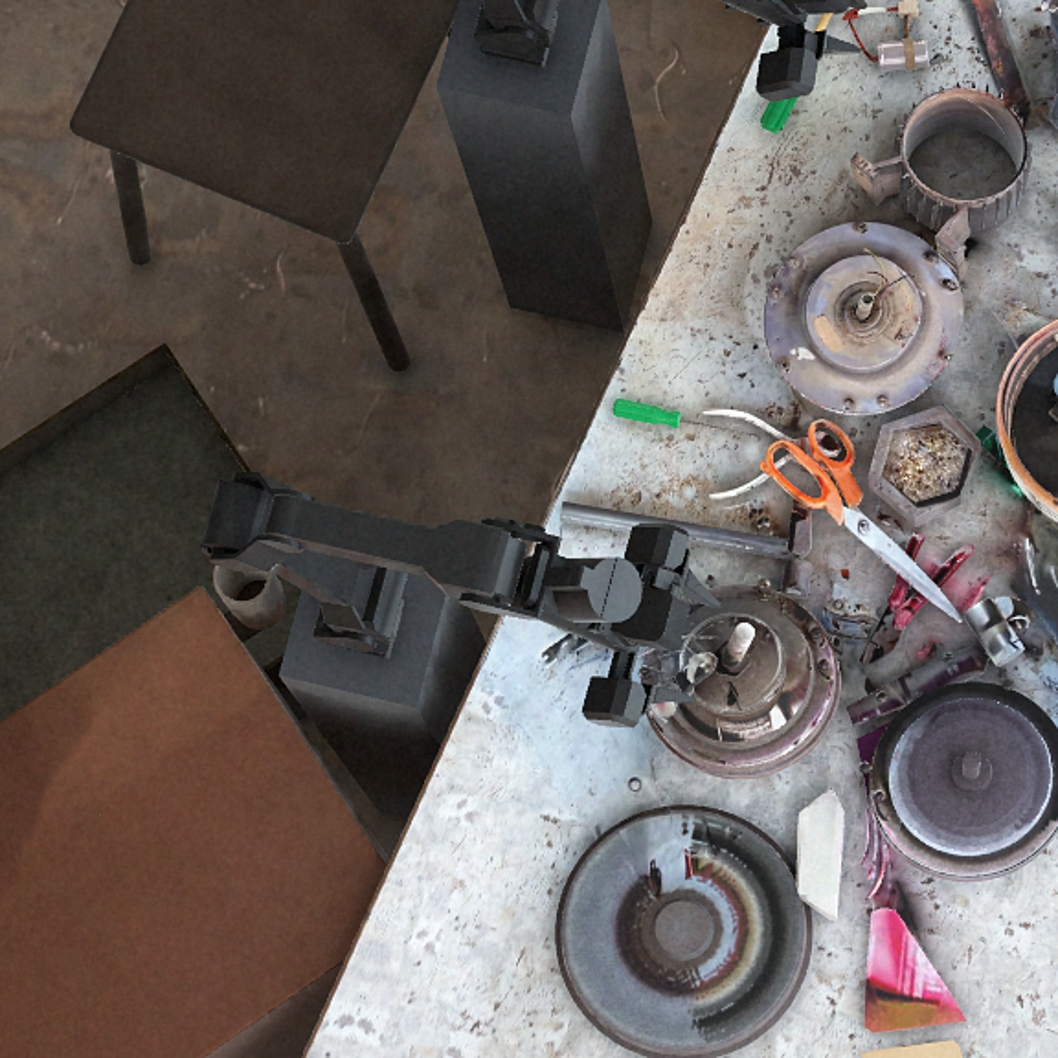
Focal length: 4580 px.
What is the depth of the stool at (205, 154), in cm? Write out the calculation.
Physical size ≈ 33.7 cm
Endpoints: (77, 137), (380, 179)
Size in pixels = sqrt((380 - 77)^2 + (179 - 137)^2) = 306 px
Depth = focal length * physical size / size in pixels = 4580 * 33.7 / 306 = 504.4 cm
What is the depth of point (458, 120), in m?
4.71
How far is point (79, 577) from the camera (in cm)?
513.4
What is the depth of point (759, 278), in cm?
454.2
